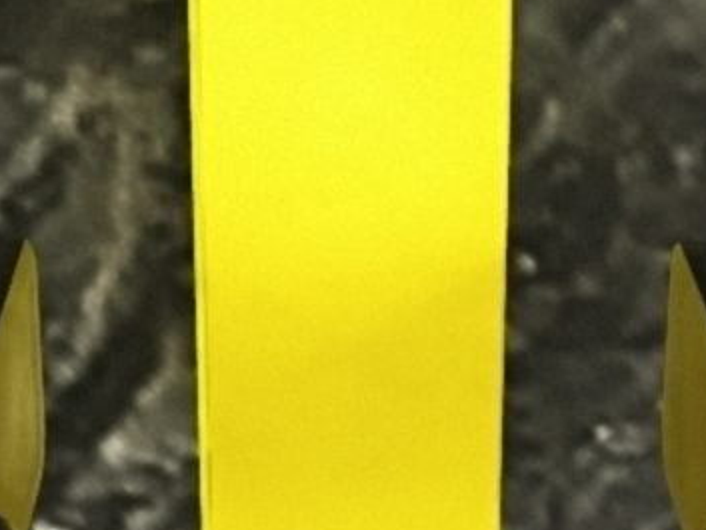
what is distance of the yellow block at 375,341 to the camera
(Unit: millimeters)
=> 200 mm
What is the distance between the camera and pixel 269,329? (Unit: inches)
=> 7.8 in
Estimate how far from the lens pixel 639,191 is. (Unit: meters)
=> 0.256 m
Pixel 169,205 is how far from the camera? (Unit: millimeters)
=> 255 mm
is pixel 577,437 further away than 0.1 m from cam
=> yep
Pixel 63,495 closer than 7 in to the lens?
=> nope
